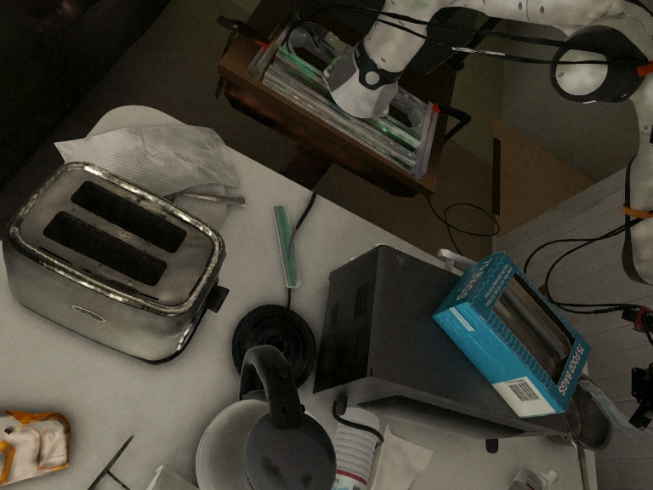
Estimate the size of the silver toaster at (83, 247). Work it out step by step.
Actual size ≈ 28.0 cm
Edges: (15, 213), (207, 309)
Apparent size = √((207 − 15)² + (309 − 213)²) = 215 px
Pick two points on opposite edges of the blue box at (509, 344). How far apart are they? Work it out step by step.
Actual size ≈ 14.5 cm
Edges: (480, 371), (553, 306)
Apparent size = √((553 − 480)² + (371 − 306)²) = 98 px
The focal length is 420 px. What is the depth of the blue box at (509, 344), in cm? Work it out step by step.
Depth = focal length × actual size / apparent size = 420 × 14.5 / 98 = 62.1 cm
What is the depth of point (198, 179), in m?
0.736
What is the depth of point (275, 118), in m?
1.077
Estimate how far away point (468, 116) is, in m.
1.196
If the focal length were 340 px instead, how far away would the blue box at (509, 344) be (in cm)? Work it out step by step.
Depth = focal length × actual size / apparent size = 340 × 14.5 / 98 = 50.3 cm
